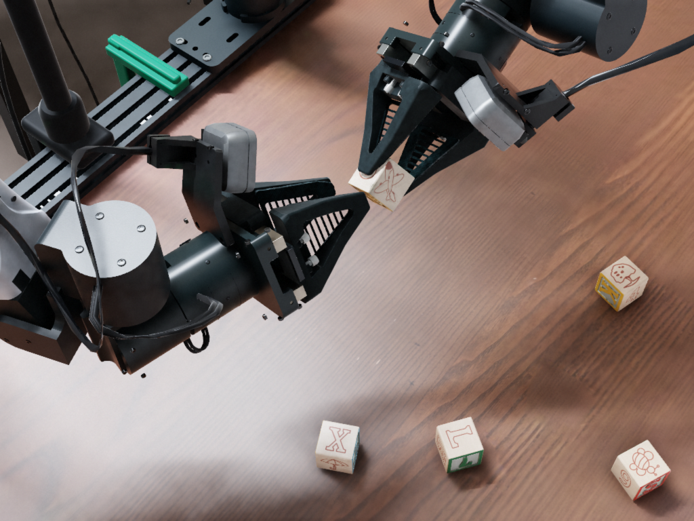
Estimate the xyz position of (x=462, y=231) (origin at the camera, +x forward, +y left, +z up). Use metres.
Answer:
(0.961, -0.108, 0.027)

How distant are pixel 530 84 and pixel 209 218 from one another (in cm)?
49.1

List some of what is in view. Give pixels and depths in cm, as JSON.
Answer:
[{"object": "white block", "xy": [381, 184], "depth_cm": 74.9}]

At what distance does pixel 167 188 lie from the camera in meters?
0.998

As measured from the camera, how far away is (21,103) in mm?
1871

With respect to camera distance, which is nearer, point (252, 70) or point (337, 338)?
point (337, 338)

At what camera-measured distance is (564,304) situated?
3.001ft

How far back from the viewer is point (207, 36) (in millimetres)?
1070

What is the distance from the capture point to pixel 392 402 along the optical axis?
0.865m

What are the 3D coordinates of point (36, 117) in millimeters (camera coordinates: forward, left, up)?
(1004, 303, 140)

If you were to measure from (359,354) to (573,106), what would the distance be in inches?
11.94

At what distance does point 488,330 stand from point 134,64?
45.4 cm

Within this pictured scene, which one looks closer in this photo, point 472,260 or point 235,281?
point 235,281

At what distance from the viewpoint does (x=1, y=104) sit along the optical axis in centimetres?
185.5

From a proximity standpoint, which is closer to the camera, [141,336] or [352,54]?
[141,336]

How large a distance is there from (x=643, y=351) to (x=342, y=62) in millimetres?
436

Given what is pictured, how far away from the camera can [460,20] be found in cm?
74.1

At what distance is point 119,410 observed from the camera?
867mm
